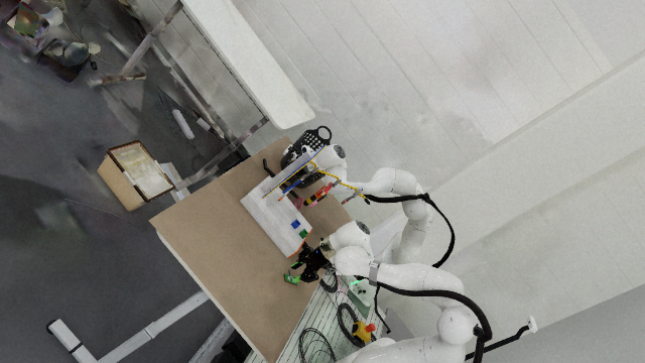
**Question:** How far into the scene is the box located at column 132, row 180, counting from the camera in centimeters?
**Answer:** approx. 239 centimeters

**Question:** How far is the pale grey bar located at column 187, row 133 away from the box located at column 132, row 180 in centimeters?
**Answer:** approx. 94 centimeters

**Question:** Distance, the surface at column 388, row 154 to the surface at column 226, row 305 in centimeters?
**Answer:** approx. 225 centimeters

